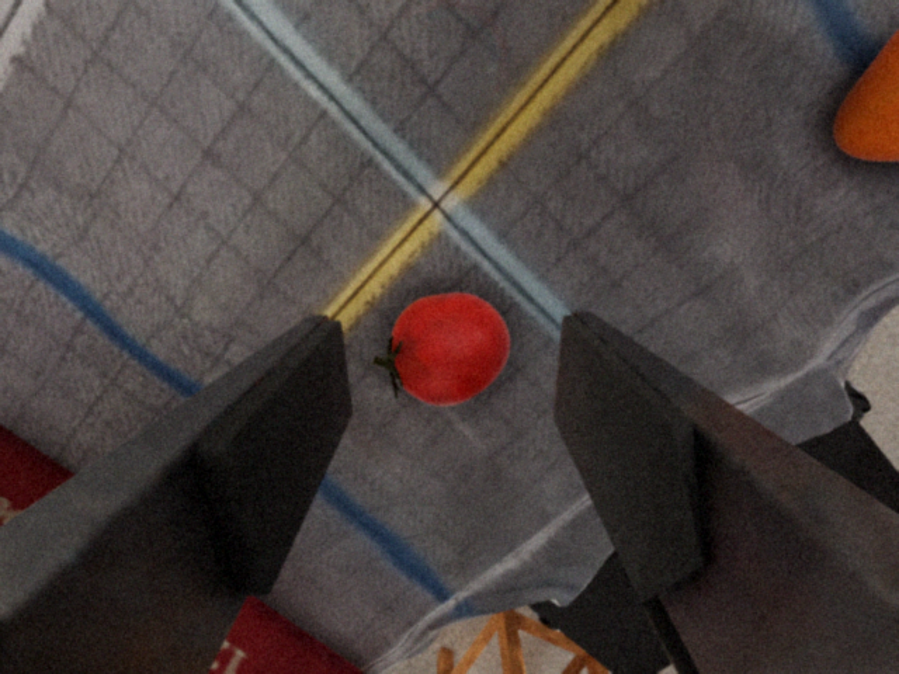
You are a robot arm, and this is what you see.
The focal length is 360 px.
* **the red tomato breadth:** 33 millimeters
